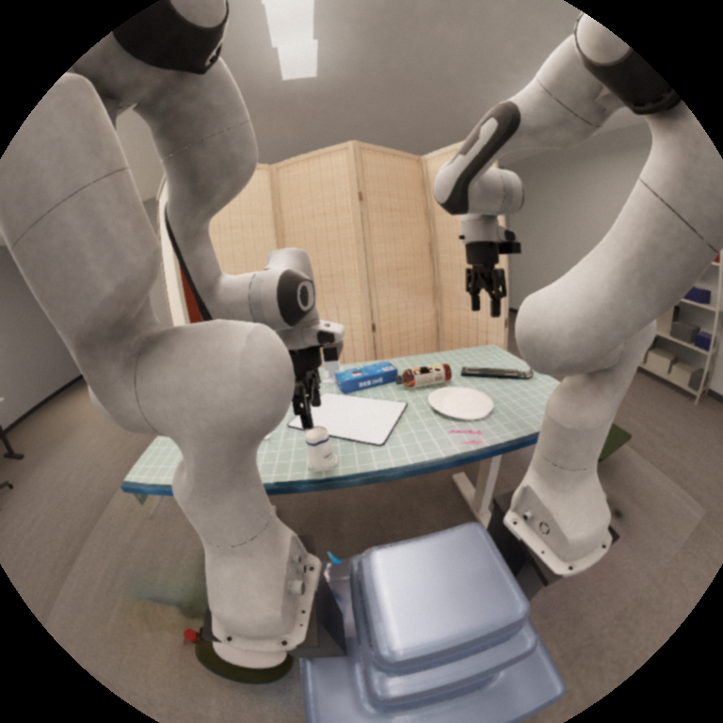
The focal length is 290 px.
- Which is nearer to us in this shot, the white paper cup at (317, 441) or the black folded laptop stand at (471, 370)? Answer in JSON.
- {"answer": "white paper cup"}
- Which is nearer to us in this shot, the brown drink bottle at (439, 373) or pixel (196, 237)? Answer in JSON.
- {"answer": "pixel (196, 237)"}
- Which is nearer to us in this shot, pixel (290, 187) or the white plate at (443, 402)? Answer in JSON.
- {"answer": "white plate at (443, 402)"}
- Which is nearer to us in this shot, pixel (152, 265) or the blue cookie box at (348, 379)? Answer in JSON.
- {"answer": "pixel (152, 265)"}
- Which is nearer to us in this shot, pixel (639, 322) or pixel (423, 281)? Answer in JSON.
- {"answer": "pixel (639, 322)"}
- Which is nearer to us in this shot, pixel (323, 586) or pixel (362, 235)? Answer in JSON.
- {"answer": "pixel (323, 586)"}
